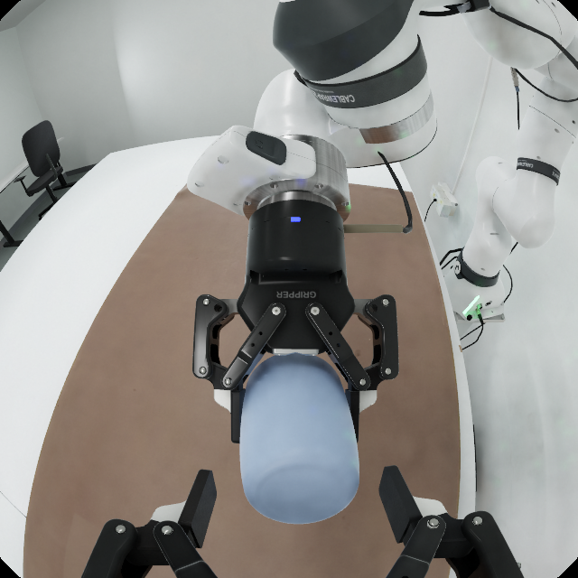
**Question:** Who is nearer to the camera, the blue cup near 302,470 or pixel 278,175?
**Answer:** the blue cup near 302,470

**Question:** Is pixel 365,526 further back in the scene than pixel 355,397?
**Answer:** yes

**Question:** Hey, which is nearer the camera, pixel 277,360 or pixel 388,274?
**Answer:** pixel 277,360

